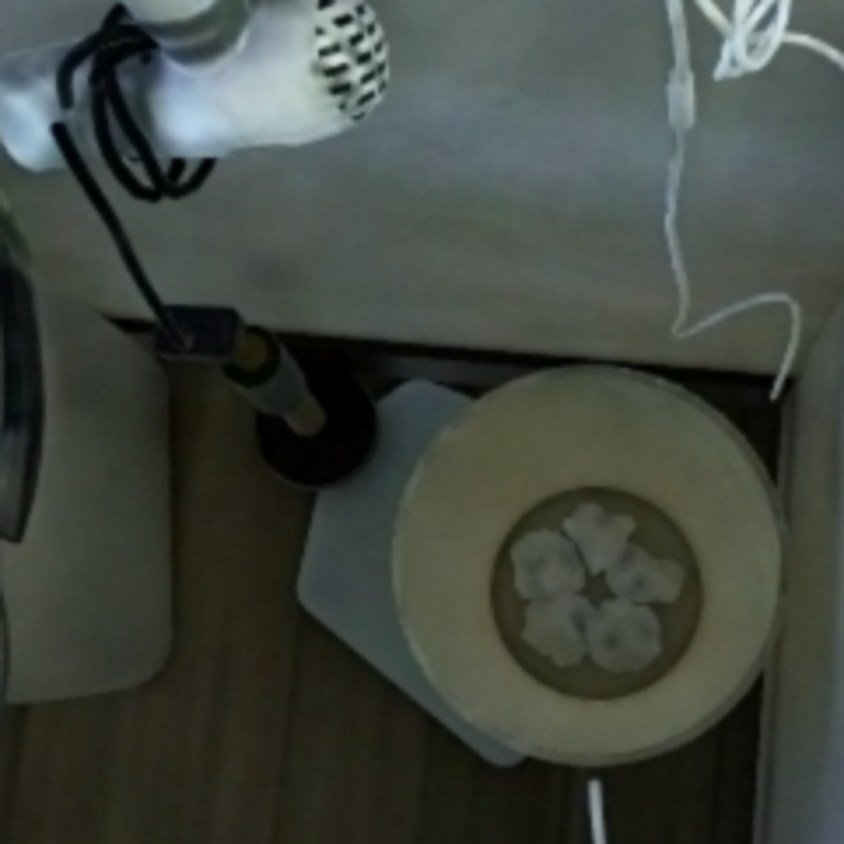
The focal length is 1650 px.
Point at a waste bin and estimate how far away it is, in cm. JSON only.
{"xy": [660, 565], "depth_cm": 139.4}
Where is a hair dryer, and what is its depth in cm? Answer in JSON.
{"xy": [169, 26], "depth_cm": 61.5}
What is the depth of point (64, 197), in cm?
106.0
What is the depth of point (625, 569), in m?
1.39
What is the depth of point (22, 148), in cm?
69.7
